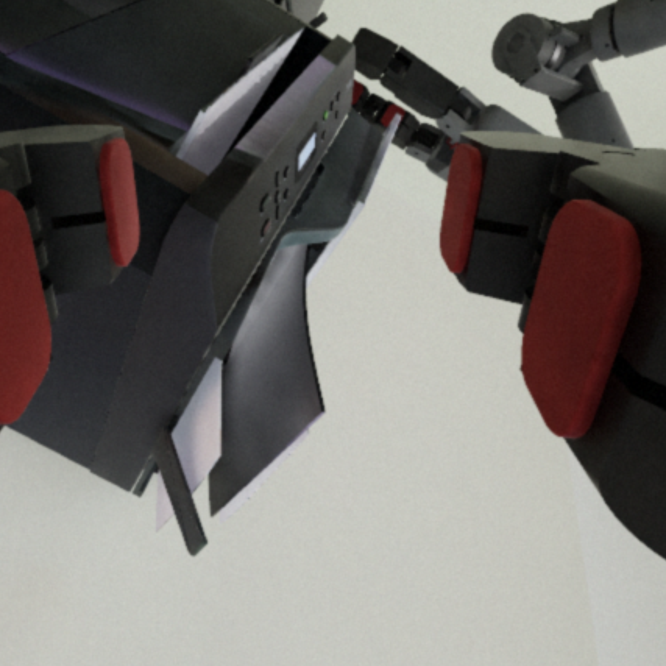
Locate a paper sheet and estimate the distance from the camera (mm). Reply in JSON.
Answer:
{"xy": [201, 123], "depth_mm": 298}

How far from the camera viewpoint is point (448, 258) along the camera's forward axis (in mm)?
149

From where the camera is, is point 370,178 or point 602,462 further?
point 370,178

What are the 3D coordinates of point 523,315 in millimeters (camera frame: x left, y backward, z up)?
(-44, -122, 5)

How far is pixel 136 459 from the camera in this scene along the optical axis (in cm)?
45.8

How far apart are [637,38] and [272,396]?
2.028 feet

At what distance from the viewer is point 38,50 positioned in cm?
27.2

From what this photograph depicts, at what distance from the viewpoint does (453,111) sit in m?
0.618

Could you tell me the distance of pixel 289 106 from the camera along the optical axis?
36.9cm

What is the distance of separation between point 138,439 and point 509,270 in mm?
386

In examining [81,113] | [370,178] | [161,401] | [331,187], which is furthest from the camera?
[370,178]

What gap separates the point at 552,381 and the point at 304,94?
37.5 cm

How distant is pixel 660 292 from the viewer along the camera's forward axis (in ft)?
0.201

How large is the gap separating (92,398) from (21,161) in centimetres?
34.6

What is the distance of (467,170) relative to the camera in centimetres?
13.3

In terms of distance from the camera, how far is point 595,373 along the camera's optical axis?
2.79 inches

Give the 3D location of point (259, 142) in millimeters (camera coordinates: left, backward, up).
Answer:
(52, -322, 129)

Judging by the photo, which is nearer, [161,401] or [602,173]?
[602,173]
